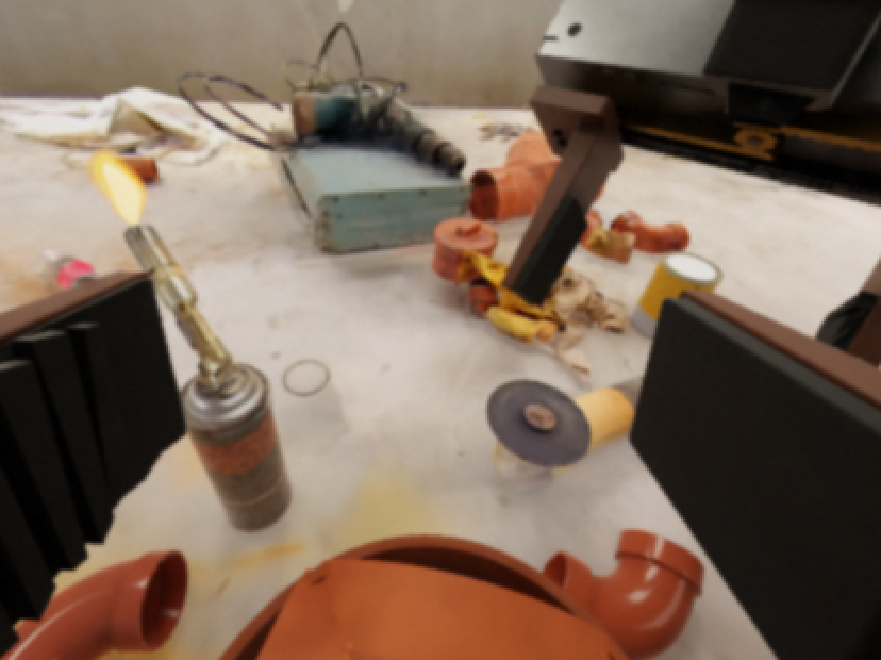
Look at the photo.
### Determine the axial distance between the fingertips and the blowtorch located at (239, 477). [cm] Reply in plain English.
Roughly 21.1 cm.

### do i go right to grab the blowtorch? True or false?
False

### the yellow angle grinder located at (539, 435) relative to the jaws, all three axes please
[cm] Reply in plain English.
11.1 cm right, 23.0 cm down and 27.8 cm forward from the fingertips.

### Which way is the orange pipe elbow located at (105, 624) from the fingertips, left or right, and how far in cm? Reply in plain English.
About 22.8 cm left.

### What depth does the camera see the orange pipe elbow located at (105, 624) at in cm? Reply in plain English.
Approximately 29.8 cm.

